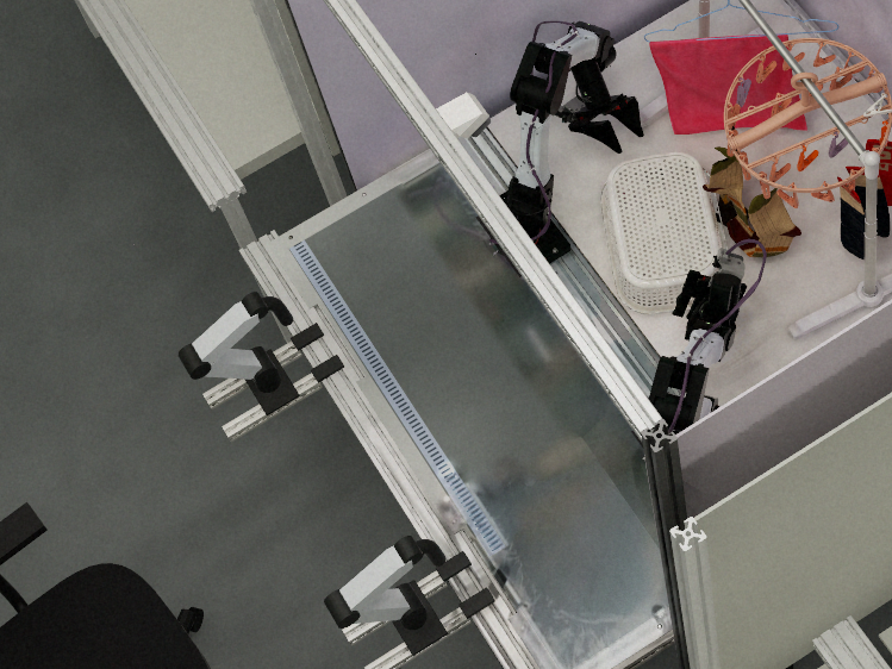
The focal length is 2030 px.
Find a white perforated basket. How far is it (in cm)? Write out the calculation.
Pixel: (616, 250)
Edge pixels: (607, 244), (721, 221)
Apparent span = √((721 − 607)² + (244 − 221)²) = 116 px
Actual span ≈ 24.5 cm
Distance from the camera = focal length × actual span ÷ apparent span = 2030 × 24.5 ÷ 116 = 428.8 cm
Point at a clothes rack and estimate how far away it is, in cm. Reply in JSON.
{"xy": [869, 298], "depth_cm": 413.5}
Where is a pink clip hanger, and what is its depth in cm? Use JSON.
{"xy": [779, 118], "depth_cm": 395.4}
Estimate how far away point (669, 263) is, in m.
4.17
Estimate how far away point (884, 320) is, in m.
3.17
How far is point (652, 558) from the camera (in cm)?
393.9
